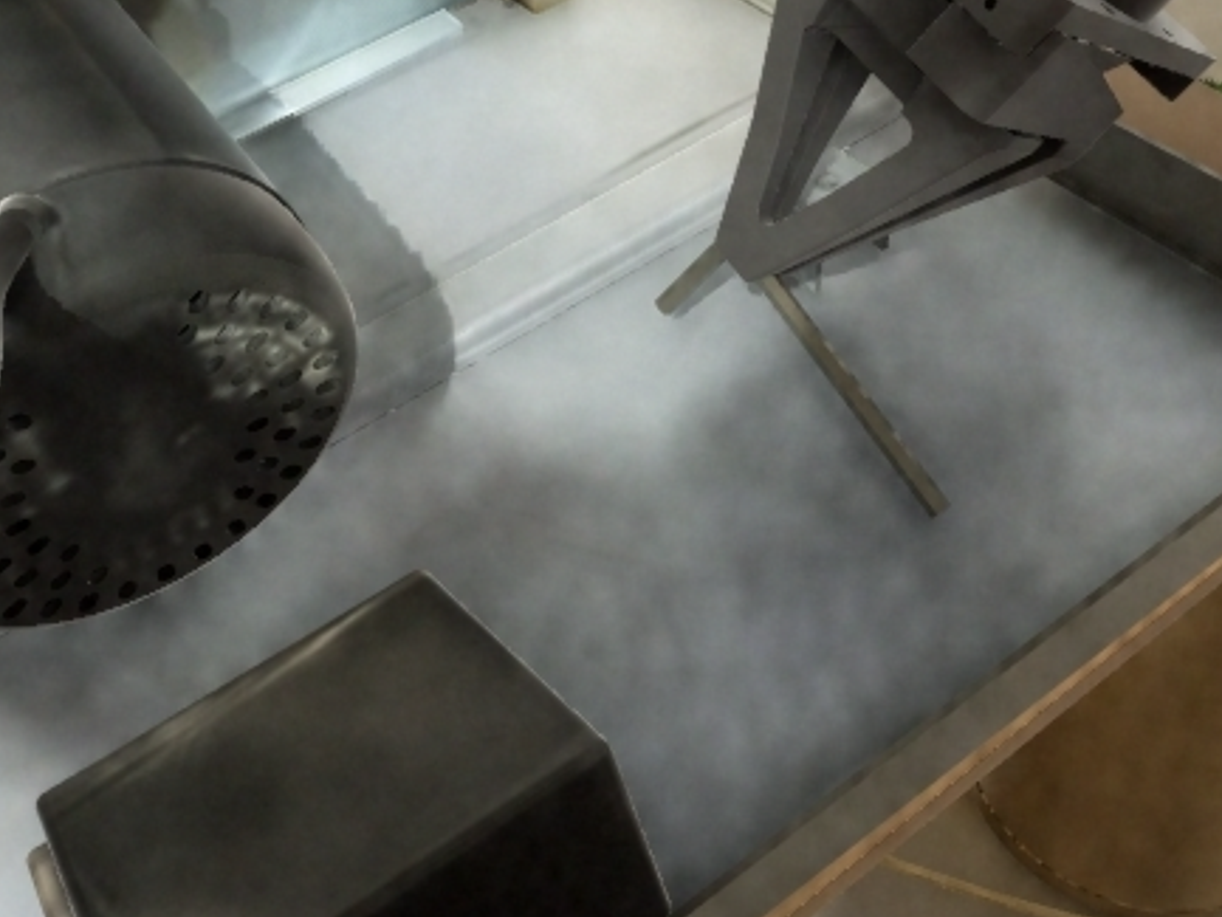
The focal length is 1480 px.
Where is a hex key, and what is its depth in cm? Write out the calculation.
Location: (817, 339)
Endpoints: (767, 279), (942, 513)
Span in pixels = √((942 − 767)² + (513 − 279)²) = 292 px
Actual span ≈ 6.7 cm
Distance from the camera = focal length × actual span / span in pixels = 1480 × 6.7 / 292 = 34.0 cm
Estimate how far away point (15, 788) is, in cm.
31.7
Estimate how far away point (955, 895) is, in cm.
120.1
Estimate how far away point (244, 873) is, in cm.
23.5
